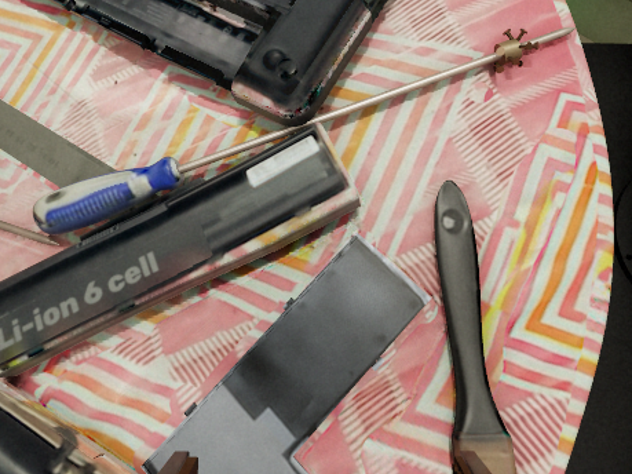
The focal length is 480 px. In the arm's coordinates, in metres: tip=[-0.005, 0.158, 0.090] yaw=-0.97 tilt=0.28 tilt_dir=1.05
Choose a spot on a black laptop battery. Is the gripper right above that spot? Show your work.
Black laptop battery: pixel (57, 301)
Spot straight below the gripper: (344, 423)
Gap right in the picture ≈ -0.143 m
Gap up in the picture ≈ 0.057 m
Picture right, in the arm's axes = (cos(yaw), sin(yaw)) = (cos(-0.97), sin(-0.97)) = (0.565, -0.825)
Picture up, in the arm's axes = (-sin(yaw), cos(yaw)) = (0.825, 0.565)
Move = gap right * picture right + gap up * picture up = -0.143 * (0.565, -0.825) + 0.057 * (0.825, 0.565) = (-0.034, 0.150) m
Target = tip + move = (-0.005, 0.158) + (-0.034, 0.150) = (-0.039, 0.308) m
Distance to move = sqrt((-0.034)^2 + 0.150^2) = 0.154 m
Lined up (within 0.02 m)? 0.154 >= 0.02, so no
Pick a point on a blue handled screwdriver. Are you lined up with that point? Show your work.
Blue handled screwdriver: pixel (168, 174)
Spot straight below the gripper: (344, 423)
Gap right in the picture ≈ -0.091 m
Gap up in the picture ≈ 0.123 m
Picture right, in the arm's axes = (cos(yaw), sin(yaw)) = (cos(-0.97), sin(-0.97)) = (0.565, -0.825)
Picture up, in the arm's axes = (-sin(yaw), cos(yaw)) = (0.825, 0.565)
Move = gap right * picture right + gap up * picture up = -0.091 * (0.565, -0.825) + 0.123 * (0.825, 0.565) = (0.050, 0.145) m
Target = tip + move = (-0.005, 0.158) + (0.050, 0.145) = (0.045, 0.303) m
Distance to move = sqrt(0.050^2 + 0.145^2) = 0.153 m
Lined up (within 0.02 m)? 0.153 >= 0.02, so no
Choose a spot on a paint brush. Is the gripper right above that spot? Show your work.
Paint brush: pixel (474, 408)
Spot straight below the gripper: (344, 423)
Gap right in the picture ≈ 0.059 m
Gap up in the picture ≈ 0.009 m
Picture right, in the arm's axes = (cos(yaw), sin(yaw)) = (cos(-0.97), sin(-0.97)) = (0.565, -0.825)
Picture up, in the arm's axes = (-sin(yaw), cos(yaw)) = (0.825, 0.565)
Move = gap right * picture right + gap up * picture up = 0.059 * (0.565, -0.825) + 0.009 * (0.825, 0.565) = (0.041, -0.044) m
Target = tip + move = (-0.005, 0.158) + (0.041, -0.044) = (0.036, 0.114) m
Distance to move = sqrt(0.041^2 + (-0.044)^2) = 0.060 m
Lined up (within 0.02 m)? 0.060 >= 0.02, so no
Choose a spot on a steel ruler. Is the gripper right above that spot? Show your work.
Steel ruler: pixel (53, 153)
Spot straight below the gripper: (344, 423)
Gap right in the picture ≈ -0.176 m
Gap up in the picture ≈ 0.146 m
Picture right, in the arm's axes = (cos(yaw), sin(yaw)) = (cos(-0.97), sin(-0.97)) = (0.565, -0.825)
Picture up, in the arm's axes = (-sin(yaw), cos(yaw)) = (0.825, 0.565)
Move = gap right * picture right + gap up * picture up = -0.176 * (0.565, -0.825) + 0.146 * (0.825, 0.565) = (0.021, 0.228) m
Target = tip + move = (-0.005, 0.158) + (0.021, 0.228) = (0.016, 0.386) m
Distance to move = sqrt(0.021^2 + 0.228^2) = 0.229 m
Lined up (within 0.02 m)? 0.229 >= 0.02, so no
